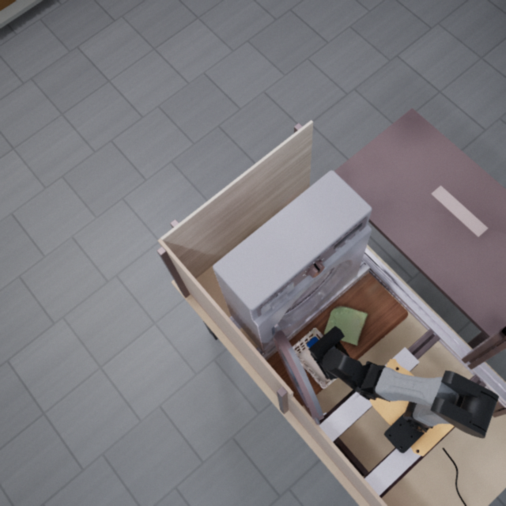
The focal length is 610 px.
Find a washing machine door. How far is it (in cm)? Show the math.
Position in the image: (290, 361)
Opposite edges: (275, 332), (320, 419)
Span in the image = √((320 - 275)² + (419 - 332)²) = 98 px
Real span ≈ 23.9 cm
Distance from the camera = focal length · real span / span in the image = 610 · 23.9 / 98 = 148.8 cm
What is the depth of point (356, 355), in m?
1.784
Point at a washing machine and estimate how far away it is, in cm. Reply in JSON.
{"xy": [331, 205], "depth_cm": 143.3}
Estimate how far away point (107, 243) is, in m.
2.907
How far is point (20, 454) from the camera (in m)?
2.588
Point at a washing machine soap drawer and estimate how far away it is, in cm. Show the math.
Position in the image: (285, 294)
Opposite edges: (260, 313), (294, 286)
Span in the image = √((294 - 260)² + (313 - 286)²) = 43 px
Real span ≈ 10.3 cm
Distance from the camera = focal length · real span / span in the image = 610 · 10.3 / 43 = 146.1 cm
